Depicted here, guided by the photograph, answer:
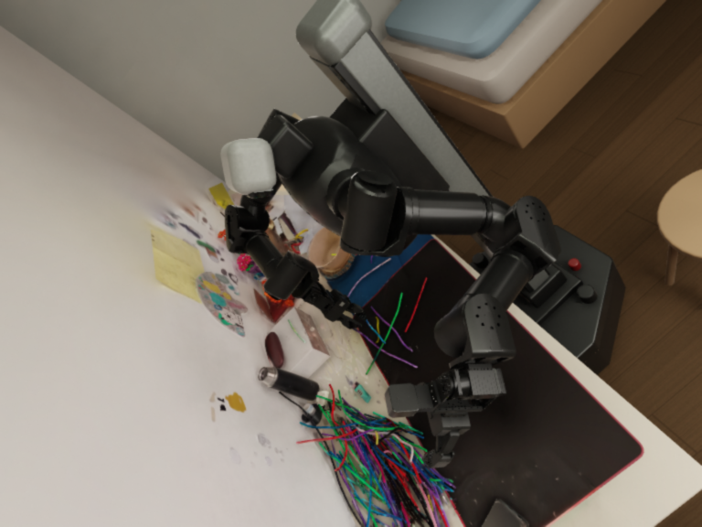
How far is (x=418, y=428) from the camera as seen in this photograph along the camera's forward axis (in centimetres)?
109.5

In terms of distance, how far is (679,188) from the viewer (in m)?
1.228

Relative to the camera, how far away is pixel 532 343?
1.002m

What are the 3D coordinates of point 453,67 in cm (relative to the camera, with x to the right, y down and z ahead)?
(55.2, -105.2, 219.1)

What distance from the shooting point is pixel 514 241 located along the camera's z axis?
0.748 metres

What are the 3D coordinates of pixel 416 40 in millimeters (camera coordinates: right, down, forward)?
(387, -1317, 2415)

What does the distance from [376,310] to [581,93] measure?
5.704ft

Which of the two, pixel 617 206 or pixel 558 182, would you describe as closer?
pixel 617 206

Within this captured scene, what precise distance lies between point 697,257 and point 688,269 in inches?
18.90

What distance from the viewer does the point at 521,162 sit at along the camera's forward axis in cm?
220.9

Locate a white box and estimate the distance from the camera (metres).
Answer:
[302, 354], 1.388 metres

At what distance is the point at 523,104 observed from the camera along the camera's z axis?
2.071 m

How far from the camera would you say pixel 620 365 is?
1.508m

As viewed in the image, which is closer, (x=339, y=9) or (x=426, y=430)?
(x=339, y=9)

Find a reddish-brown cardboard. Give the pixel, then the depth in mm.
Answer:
(277, 309), 1717 mm

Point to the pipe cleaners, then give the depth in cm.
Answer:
(411, 457), 102.9 cm

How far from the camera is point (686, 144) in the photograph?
1711mm

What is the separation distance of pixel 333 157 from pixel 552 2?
5.963 feet

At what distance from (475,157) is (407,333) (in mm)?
1566

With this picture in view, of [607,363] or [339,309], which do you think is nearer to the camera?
[339,309]
